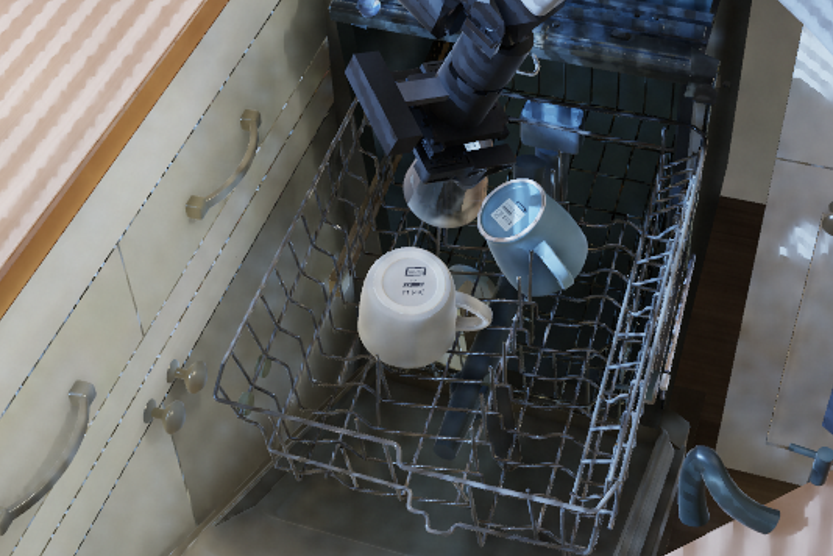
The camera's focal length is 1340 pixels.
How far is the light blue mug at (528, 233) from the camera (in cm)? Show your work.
Physical span ≈ 12.4 cm
Edges: (495, 189), (569, 287)
Span in the image = √((569 - 495)² + (287 - 189)²) = 123 px
Distance = focal length · physical span / span in the image = 1340 · 12.4 / 123 = 135.1 cm
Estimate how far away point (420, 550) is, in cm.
136.2
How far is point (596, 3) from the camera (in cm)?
130.5
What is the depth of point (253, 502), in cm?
138.5
